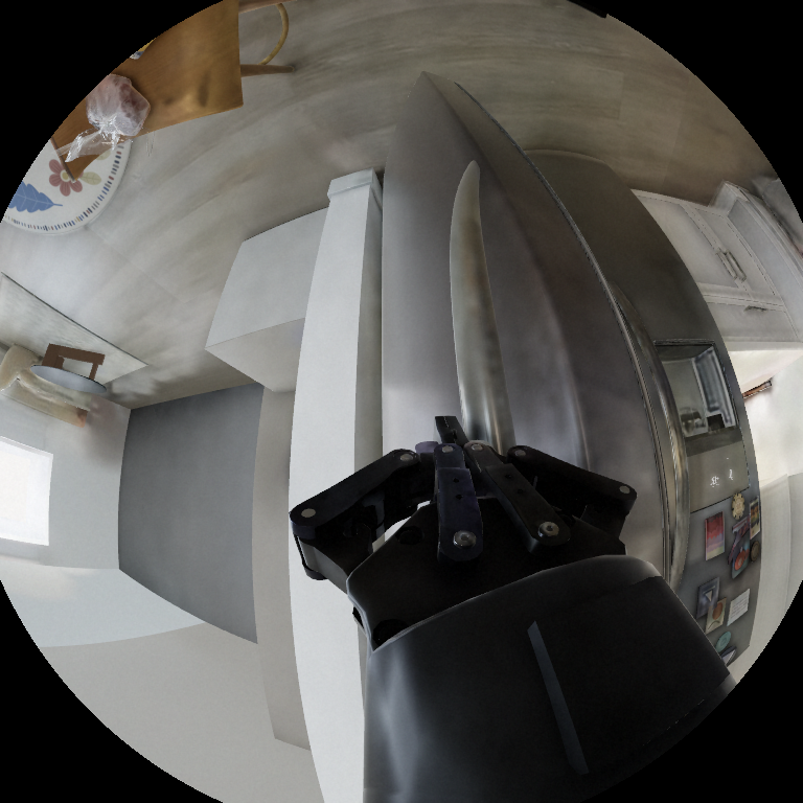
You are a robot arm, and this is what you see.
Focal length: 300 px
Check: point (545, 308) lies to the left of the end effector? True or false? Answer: false
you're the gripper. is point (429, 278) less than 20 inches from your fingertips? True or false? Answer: true
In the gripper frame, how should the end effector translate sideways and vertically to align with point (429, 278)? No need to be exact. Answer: right: 1 inch, up: 4 inches
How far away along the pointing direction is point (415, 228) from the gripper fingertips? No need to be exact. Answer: 14 inches
